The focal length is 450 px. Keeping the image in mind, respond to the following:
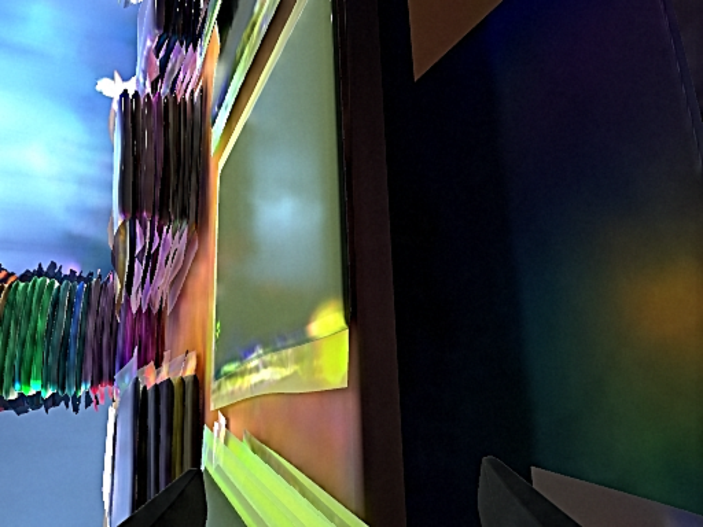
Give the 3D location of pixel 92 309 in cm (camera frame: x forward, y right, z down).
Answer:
(95.3, -54.3, 9.7)

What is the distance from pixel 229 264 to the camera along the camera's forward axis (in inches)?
19.19

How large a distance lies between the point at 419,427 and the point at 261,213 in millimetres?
394

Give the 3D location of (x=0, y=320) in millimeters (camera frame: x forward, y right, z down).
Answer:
(872, -674, 109)

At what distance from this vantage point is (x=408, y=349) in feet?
2.179

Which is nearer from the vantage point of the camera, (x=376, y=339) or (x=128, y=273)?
(x=376, y=339)

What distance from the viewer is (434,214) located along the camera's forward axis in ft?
2.085

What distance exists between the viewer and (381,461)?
24.9 centimetres

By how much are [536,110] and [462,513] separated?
0.476m

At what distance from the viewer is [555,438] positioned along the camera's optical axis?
44.4 cm

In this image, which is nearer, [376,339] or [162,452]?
[376,339]

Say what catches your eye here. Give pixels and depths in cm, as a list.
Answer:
- thin flat pack (128,470): 59.2 cm

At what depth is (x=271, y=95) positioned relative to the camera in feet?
1.320

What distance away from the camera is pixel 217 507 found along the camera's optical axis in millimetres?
318

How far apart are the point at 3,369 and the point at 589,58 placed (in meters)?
1.061

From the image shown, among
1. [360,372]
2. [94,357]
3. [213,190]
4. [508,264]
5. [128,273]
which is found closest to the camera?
[360,372]

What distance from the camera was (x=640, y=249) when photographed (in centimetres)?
38.7

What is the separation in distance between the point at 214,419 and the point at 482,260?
370 millimetres
